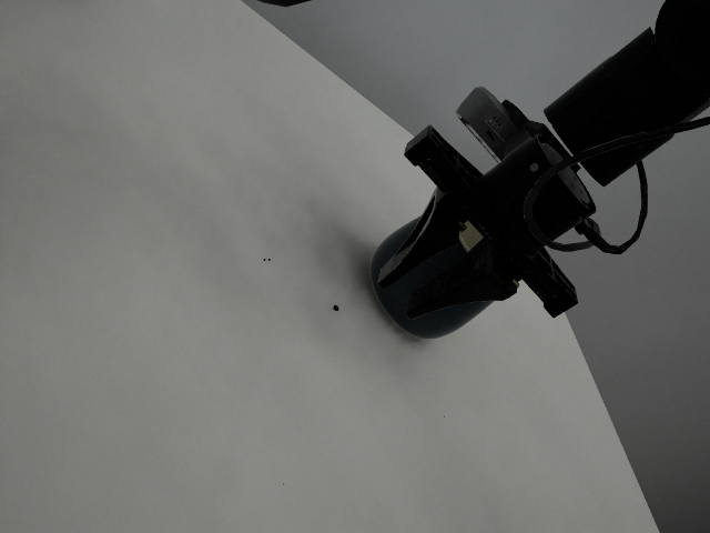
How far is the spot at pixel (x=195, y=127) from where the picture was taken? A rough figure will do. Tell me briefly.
The spot at pixel (x=195, y=127) is at a depth of 20 inches.
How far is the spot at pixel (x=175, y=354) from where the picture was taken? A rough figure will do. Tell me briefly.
The spot at pixel (x=175, y=354) is at a depth of 14 inches.
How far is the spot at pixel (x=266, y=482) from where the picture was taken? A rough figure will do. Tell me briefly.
The spot at pixel (x=266, y=482) is at a depth of 14 inches.
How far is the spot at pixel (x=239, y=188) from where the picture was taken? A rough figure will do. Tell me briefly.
The spot at pixel (x=239, y=188) is at a depth of 20 inches.
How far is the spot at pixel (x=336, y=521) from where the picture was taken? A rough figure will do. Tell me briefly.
The spot at pixel (x=336, y=521) is at a depth of 15 inches.
